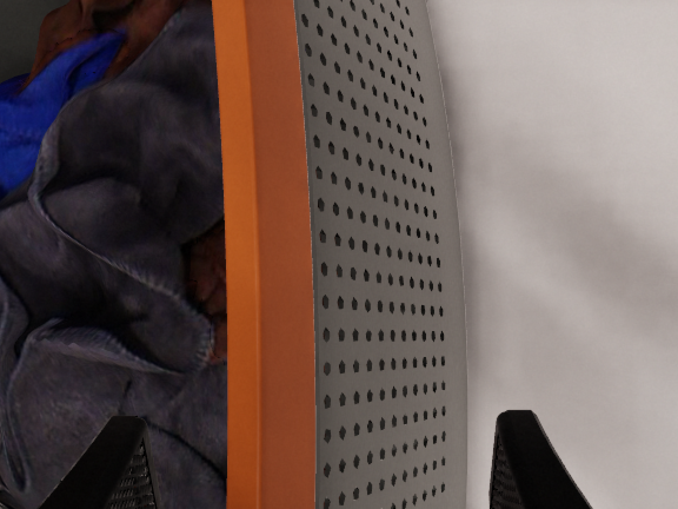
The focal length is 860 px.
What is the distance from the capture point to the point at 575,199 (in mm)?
371

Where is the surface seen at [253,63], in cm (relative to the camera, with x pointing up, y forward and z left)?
(4.9, 22.2, 2.2)

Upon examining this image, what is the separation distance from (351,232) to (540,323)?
12.7cm

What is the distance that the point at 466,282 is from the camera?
1.284ft

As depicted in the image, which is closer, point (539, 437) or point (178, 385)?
point (539, 437)

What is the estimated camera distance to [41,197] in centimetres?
35.1

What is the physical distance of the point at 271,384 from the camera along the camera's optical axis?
214mm

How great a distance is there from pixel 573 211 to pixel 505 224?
0.031 meters

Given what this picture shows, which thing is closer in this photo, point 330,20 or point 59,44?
point 330,20

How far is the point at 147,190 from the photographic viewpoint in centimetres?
36.2

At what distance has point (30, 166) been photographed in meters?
0.400

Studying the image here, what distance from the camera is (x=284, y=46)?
9.35 inches

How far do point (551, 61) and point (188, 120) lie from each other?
163 mm

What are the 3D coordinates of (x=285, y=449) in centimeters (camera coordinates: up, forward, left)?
(-4.9, 21.7, 1.3)

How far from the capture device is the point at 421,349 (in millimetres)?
332

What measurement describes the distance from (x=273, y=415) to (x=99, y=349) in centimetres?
15.6

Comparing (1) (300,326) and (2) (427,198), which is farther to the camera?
(2) (427,198)
